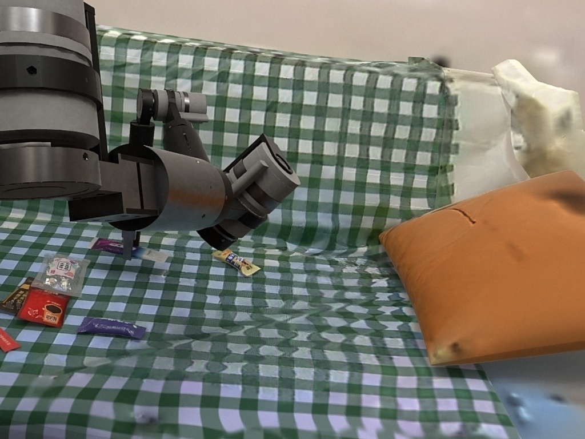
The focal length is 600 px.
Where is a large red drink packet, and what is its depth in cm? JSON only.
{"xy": [50, 309], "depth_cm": 103.5}
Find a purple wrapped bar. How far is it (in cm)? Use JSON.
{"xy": [91, 326], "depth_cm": 101.2}
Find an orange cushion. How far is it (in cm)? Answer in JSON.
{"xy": [530, 303], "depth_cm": 100.9}
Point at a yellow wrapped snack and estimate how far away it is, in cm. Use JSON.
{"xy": [240, 265], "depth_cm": 126.9}
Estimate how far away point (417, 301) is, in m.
1.125
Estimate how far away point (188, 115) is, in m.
1.068
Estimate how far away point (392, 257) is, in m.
1.323
